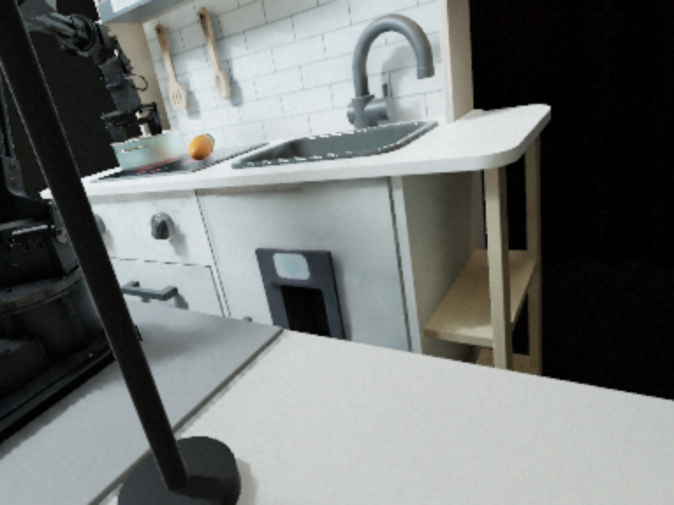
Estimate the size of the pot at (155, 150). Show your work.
Real span ≈ 10.8 cm
Edge pixels: (118, 158), (181, 144)
Apparent span = √((181 − 118)² + (158 − 144)²) = 65 px
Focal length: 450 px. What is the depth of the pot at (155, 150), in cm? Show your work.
Depth = focal length × real span ÷ apparent span = 450 × 10.8 ÷ 65 = 74.8 cm
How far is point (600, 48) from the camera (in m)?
1.080
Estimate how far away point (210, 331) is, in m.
0.432
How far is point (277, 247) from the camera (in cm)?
54.6
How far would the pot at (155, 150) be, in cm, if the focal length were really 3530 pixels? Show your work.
Depth = focal length × real span ÷ apparent span = 3530 × 10.8 ÷ 65 = 586.5 cm
